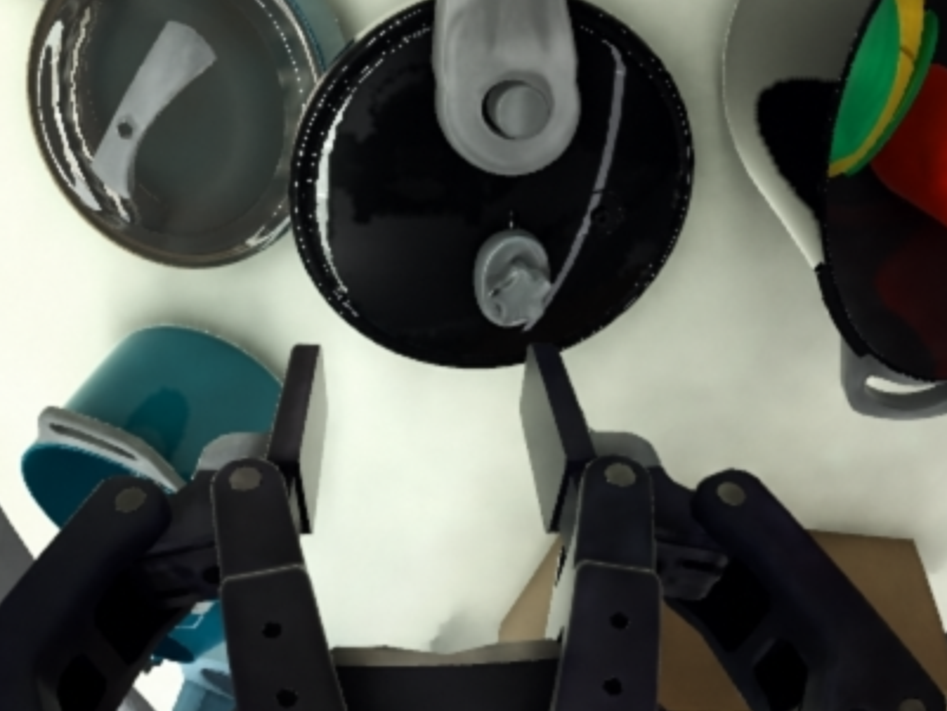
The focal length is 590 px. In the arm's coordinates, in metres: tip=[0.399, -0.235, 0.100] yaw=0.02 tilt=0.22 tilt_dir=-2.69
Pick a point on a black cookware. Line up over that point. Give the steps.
Black cookware: at (508, 175)
Where the gripper would land: (451, 273)
Gap right in the image: about 0.014 m
Gap up in the image: about 0.030 m
Image right, in the arm's axes = (cos(yaw), sin(yaw)) = (cos(0.02), sin(0.02)) = (1.000, 0.020)
Image up, in the arm's axes = (-sin(yaw), cos(yaw)) = (-0.020, 1.000)
Move = gap right * image right + gap up * image up = 0.014 * (1.000, 0.020) + 0.030 * (-0.020, 1.000) = (0.013, 0.030) m
New position = tip + move = (0.399, -0.235) + (0.013, 0.030) = (0.412, -0.205) m
Distance to move = sqrt(0.013^2 + 0.030^2) = 0.033 m
Already lined up (within 0.02 m)? 0.033 >= 0.02, so no
